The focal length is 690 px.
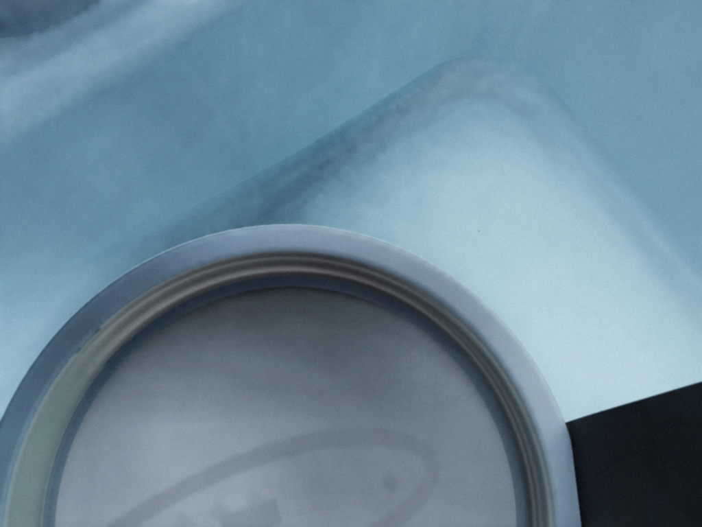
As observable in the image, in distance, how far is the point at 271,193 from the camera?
5.65 inches

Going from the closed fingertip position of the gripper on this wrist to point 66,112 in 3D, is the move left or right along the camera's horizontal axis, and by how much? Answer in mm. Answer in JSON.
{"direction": "left", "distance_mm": 31}

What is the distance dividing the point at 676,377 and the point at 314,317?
88mm

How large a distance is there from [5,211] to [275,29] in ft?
0.16

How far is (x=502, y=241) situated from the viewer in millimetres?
145

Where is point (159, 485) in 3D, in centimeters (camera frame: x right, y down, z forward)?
(-2.3, 2.6, 8.1)

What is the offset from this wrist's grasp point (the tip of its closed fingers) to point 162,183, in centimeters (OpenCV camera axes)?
(-2.5, -4.1, 2.9)

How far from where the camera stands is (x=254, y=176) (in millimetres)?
138

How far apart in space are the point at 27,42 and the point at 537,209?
0.10 meters

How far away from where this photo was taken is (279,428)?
0.271ft

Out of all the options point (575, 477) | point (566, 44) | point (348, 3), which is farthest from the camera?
point (566, 44)

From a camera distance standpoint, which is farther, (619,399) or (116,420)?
(619,399)

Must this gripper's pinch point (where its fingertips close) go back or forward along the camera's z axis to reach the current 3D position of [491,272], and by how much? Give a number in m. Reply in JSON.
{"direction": "forward", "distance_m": 0.050}

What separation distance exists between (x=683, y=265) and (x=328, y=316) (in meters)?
0.09

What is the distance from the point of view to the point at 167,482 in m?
0.08

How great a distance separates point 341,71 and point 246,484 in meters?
0.08

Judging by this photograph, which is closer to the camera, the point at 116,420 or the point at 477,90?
the point at 116,420

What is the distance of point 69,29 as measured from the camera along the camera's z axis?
0.308 feet

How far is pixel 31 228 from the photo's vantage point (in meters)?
0.11

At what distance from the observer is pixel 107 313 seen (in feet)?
0.26

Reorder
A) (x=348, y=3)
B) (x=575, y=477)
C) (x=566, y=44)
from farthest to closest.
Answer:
(x=566, y=44), (x=348, y=3), (x=575, y=477)

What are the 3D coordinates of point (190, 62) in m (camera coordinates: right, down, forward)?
(-0.024, -0.030, 0.103)

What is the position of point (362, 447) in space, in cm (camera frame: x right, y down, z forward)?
(0.1, 2.2, 8.2)

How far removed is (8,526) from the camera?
0.07 meters

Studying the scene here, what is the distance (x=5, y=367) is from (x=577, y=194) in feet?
0.39

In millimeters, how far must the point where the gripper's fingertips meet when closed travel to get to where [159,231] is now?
59

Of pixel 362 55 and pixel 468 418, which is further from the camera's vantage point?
pixel 362 55
